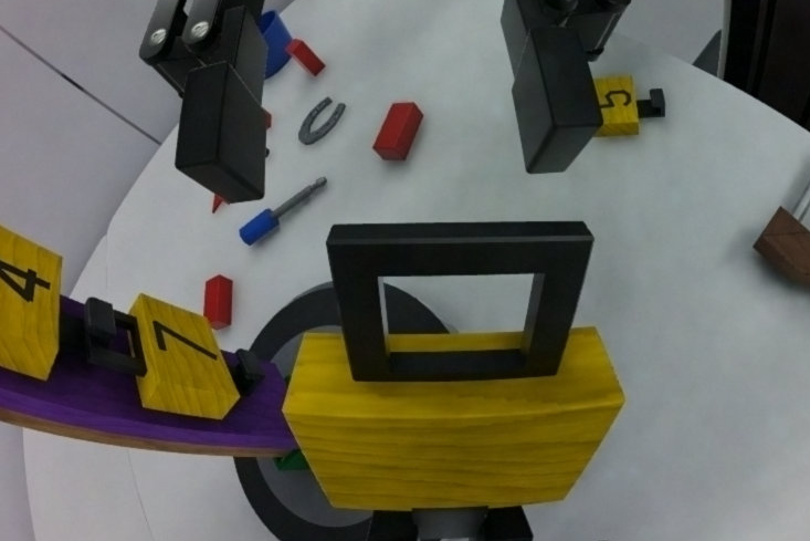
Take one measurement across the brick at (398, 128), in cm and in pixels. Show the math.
Physical size ≈ 4.4 cm
Endpoints: (386, 160), (410, 101)
Size in pixels = √((410 − 386)² + (160 − 101)²) = 64 px
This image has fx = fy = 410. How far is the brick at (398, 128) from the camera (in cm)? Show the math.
Distance from the camera = focal length × physical size ÷ size in pixels = 410 × 4.4 ÷ 64 = 28.2 cm
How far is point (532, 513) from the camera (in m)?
0.150
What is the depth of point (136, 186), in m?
0.535
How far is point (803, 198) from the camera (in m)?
0.131
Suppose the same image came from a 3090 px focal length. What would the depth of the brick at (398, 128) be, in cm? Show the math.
Distance from the camera = focal length × physical size ÷ size in pixels = 3090 × 4.4 ÷ 64 = 212.4 cm
